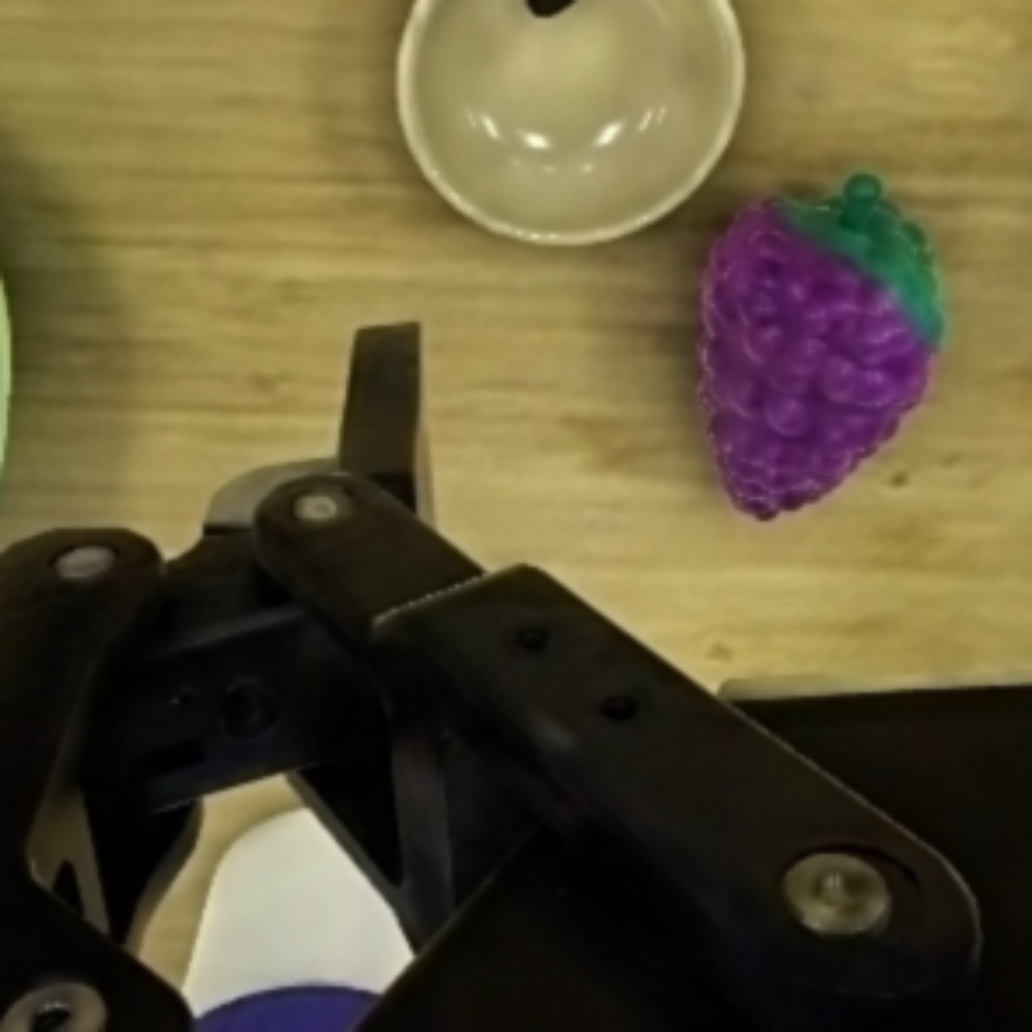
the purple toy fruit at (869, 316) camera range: 28 cm
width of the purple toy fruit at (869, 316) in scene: 5 cm
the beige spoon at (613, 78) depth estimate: 30 cm
